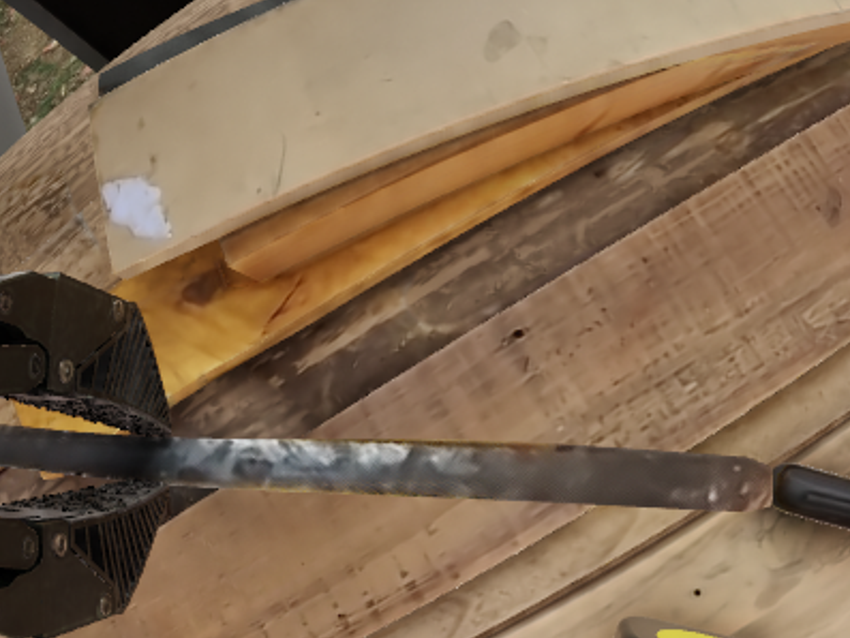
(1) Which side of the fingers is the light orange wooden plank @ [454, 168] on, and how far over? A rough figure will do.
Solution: 9 centimetres to the right
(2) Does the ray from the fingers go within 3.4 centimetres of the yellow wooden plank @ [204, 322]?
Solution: no
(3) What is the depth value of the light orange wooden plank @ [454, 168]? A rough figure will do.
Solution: 24 centimetres
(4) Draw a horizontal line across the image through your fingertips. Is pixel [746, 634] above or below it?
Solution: below
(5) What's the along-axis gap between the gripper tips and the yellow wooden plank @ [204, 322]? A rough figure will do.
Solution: 8 centimetres
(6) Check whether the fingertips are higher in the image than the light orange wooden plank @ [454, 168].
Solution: no
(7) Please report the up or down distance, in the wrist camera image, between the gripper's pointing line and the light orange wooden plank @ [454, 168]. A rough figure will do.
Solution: 10 centimetres up
